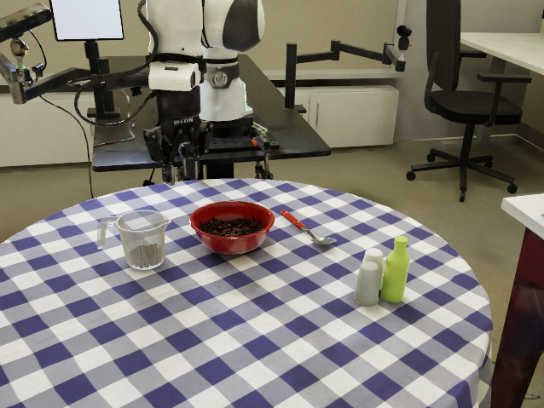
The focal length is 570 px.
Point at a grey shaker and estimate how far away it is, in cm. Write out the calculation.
Pixel: (362, 290)
Edge pixels: (365, 306), (368, 261)
Apparent size = sqrt((368 - 365)^2 + (306 - 261)^2) = 45 px
True size ≈ 7.8 cm
Depth = focal length * true size / apparent size = 570 * 7.8 / 45 = 98.8 cm
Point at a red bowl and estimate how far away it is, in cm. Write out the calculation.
Pixel: (251, 242)
Edge pixels: (192, 227), (270, 227)
Apparent size = 270 - 192 = 78 px
True size ≈ 14.5 cm
Depth = focal length * true size / apparent size = 570 * 14.5 / 78 = 106.0 cm
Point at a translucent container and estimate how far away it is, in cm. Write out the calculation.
Pixel: (133, 227)
Edge pixels: (134, 211), (134, 268)
Apparent size = 268 - 211 = 57 px
True size ≈ 10.6 cm
Depth = focal length * true size / apparent size = 570 * 10.6 / 57 = 106.0 cm
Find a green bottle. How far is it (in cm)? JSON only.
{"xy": [398, 258], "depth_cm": 94.6}
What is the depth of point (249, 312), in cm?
94.0
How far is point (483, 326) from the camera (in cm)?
94.1
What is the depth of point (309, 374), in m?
0.819
